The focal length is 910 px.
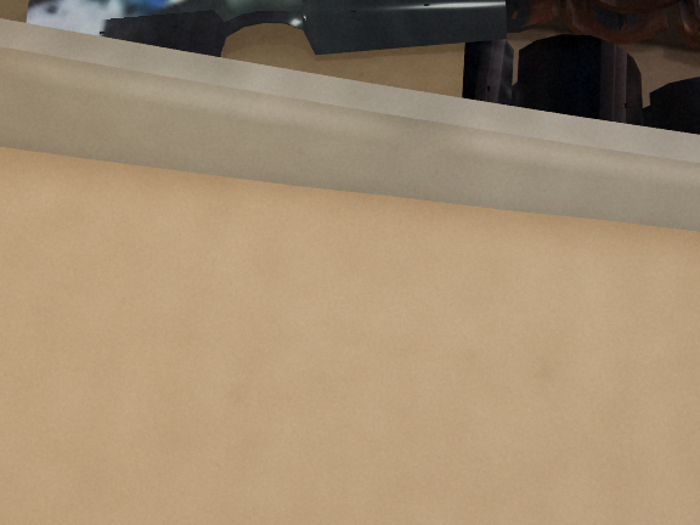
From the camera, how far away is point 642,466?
86 mm

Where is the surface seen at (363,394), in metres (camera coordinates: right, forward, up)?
(0.001, 0.088, -0.013)

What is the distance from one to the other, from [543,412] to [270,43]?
0.539 feet

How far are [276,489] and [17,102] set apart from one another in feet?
0.148

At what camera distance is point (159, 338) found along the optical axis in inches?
3.50

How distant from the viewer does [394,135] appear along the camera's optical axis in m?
0.086

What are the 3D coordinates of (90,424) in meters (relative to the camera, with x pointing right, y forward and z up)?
(-0.025, 0.087, -0.016)

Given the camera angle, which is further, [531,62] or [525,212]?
[531,62]

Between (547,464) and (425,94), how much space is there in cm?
3.7

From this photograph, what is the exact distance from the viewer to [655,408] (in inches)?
3.44

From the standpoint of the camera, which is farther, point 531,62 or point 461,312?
point 531,62

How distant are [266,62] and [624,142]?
154 mm

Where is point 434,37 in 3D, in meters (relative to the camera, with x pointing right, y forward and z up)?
(0.021, 0.223, 0.055)

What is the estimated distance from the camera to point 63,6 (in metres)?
0.226

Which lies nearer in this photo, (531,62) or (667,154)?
(667,154)

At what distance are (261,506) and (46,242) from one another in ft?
0.111

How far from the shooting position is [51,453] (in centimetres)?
8.6

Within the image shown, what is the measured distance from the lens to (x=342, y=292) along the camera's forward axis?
90 mm

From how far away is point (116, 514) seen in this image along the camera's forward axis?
0.278 feet

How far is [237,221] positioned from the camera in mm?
92

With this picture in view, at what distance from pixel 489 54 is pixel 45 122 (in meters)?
0.164
